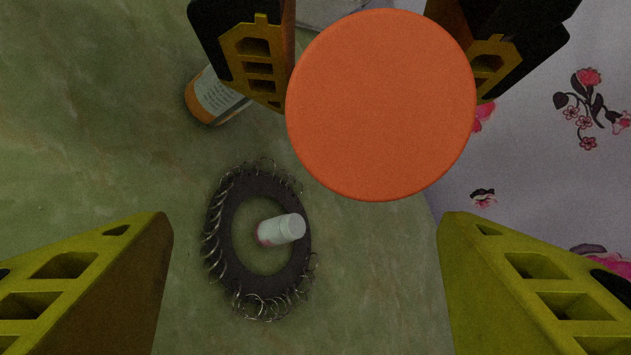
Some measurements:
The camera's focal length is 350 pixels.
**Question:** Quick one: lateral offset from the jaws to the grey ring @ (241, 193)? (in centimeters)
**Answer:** left by 7.3 cm

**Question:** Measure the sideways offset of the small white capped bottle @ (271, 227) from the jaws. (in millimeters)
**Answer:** left by 40 mm

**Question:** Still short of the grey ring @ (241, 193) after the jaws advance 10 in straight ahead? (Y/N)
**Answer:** N

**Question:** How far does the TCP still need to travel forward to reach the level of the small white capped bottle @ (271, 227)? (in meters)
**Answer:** approximately 0.141 m

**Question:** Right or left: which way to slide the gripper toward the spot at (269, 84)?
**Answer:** left

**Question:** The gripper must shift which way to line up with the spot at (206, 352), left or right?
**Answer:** left

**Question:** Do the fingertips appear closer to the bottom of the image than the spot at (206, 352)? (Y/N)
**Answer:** N

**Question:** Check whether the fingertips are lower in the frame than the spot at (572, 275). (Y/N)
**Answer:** N

